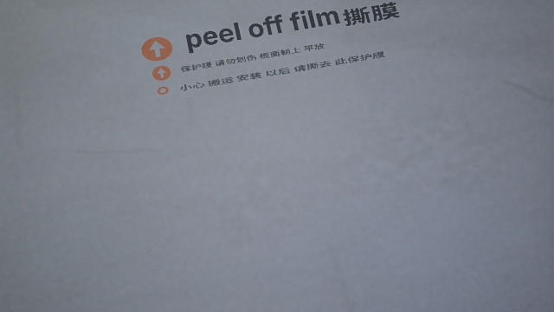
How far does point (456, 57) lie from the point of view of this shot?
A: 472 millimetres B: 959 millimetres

B: 959 millimetres

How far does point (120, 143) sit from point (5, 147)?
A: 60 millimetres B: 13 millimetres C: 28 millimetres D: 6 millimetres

A: 60 millimetres

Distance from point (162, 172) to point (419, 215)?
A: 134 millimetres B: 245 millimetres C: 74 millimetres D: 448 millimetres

A: 134 millimetres

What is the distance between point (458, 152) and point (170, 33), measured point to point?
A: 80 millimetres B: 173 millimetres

B: 173 millimetres

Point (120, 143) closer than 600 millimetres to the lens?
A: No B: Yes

A: No

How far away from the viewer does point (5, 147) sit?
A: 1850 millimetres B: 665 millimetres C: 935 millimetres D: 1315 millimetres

C: 935 millimetres

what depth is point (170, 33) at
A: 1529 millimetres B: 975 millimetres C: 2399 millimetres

B: 975 millimetres

